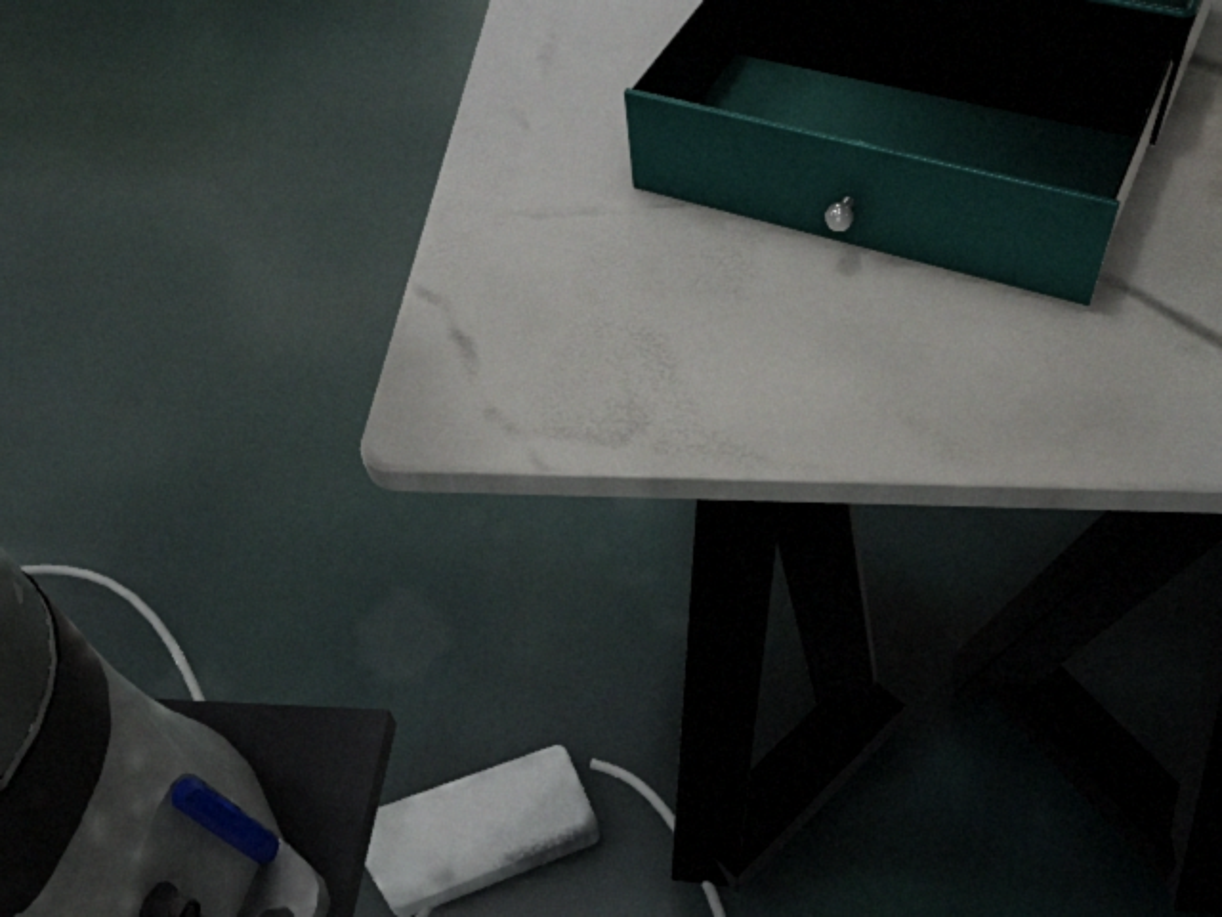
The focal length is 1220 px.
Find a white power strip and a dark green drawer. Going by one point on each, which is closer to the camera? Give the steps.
White power strip: pixel (478, 812), depth ≈ 116.9 cm
Dark green drawer: pixel (865, 146), depth ≈ 56.5 cm
Compare the depths: 56.5 < 116.9
Closer to the camera: dark green drawer
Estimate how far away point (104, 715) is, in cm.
35.3
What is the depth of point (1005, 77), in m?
0.647
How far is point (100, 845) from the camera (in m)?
0.345
